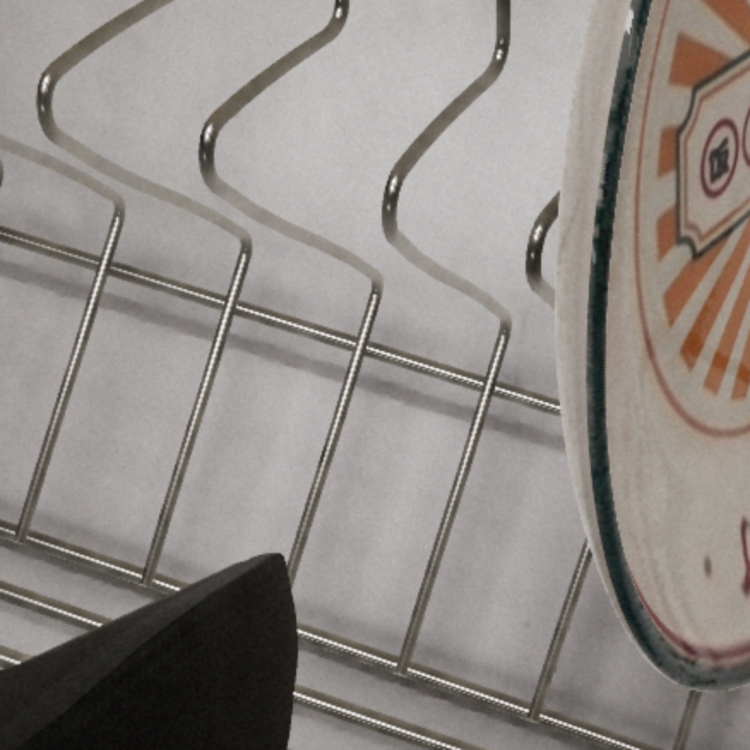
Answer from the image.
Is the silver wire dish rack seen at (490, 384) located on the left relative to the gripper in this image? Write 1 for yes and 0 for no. 1
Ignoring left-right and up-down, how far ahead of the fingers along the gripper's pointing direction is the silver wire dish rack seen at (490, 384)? 12.4 cm
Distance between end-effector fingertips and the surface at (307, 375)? 20.9 cm
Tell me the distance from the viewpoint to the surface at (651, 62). 16.6 cm
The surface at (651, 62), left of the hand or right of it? right
